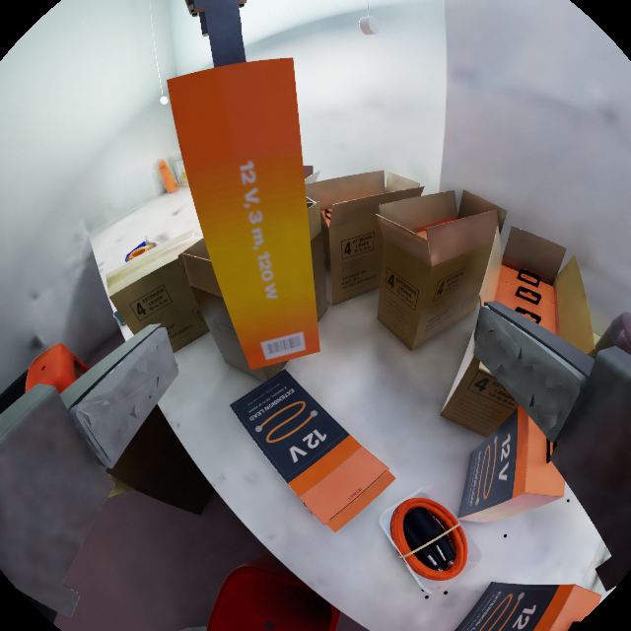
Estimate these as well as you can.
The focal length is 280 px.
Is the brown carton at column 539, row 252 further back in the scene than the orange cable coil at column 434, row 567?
yes
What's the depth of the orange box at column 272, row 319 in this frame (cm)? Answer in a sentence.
The range from the camera to the orange box at column 272, row 319 is 16.9cm.
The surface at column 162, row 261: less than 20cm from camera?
no
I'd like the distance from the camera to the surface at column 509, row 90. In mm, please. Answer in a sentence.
The depth of the surface at column 509, row 90 is 316mm.
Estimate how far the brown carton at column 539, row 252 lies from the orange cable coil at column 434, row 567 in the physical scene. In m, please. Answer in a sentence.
The straight-line distance between the orange cable coil at column 434, row 567 and the brown carton at column 539, row 252 is 0.502m.
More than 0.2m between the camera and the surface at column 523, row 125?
yes
